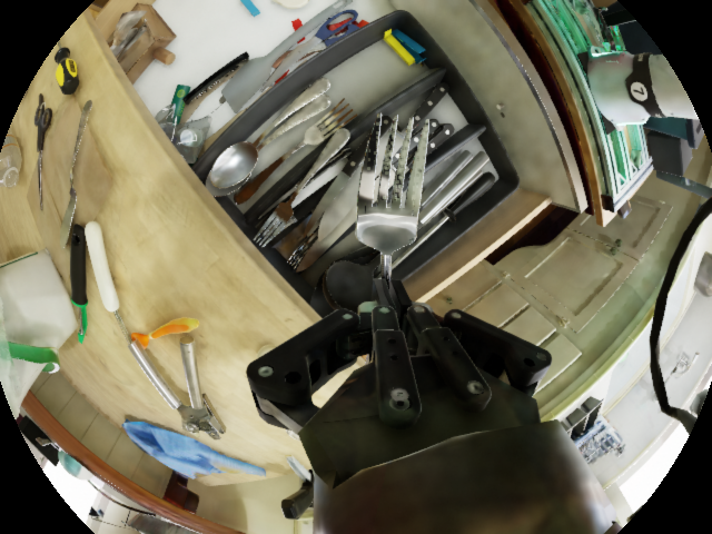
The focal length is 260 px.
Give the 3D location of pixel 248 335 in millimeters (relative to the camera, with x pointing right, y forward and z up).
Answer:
(-111, 245, -71)

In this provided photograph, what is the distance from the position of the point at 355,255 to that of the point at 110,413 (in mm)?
660

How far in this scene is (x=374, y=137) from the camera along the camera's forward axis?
12.7 centimetres

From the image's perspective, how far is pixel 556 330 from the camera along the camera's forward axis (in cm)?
62.8

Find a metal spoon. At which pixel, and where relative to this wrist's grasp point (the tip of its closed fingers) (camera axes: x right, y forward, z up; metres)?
(241,155), offset (-0.187, 0.161, 0.182)

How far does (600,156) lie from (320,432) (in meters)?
0.644

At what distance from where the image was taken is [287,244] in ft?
1.284

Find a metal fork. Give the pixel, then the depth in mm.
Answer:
(402, 226), 163 mm

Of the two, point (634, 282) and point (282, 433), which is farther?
point (634, 282)

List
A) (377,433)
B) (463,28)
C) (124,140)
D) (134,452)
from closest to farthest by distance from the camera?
1. (377,433)
2. (124,140)
3. (463,28)
4. (134,452)

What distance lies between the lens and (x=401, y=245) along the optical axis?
0.541ft

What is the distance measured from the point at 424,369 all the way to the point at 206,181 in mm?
378

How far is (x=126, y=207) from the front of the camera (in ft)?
0.596

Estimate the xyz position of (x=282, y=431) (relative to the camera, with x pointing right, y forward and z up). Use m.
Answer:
(-0.109, 0.316, -0.242)

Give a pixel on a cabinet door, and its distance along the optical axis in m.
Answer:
(592, 277), 0.639 m

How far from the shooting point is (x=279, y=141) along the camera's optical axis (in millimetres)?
336

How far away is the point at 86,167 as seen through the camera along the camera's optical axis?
0.503ft

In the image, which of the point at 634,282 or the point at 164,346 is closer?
the point at 164,346

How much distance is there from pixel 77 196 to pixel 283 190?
293 millimetres

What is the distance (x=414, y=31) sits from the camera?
0.256 meters
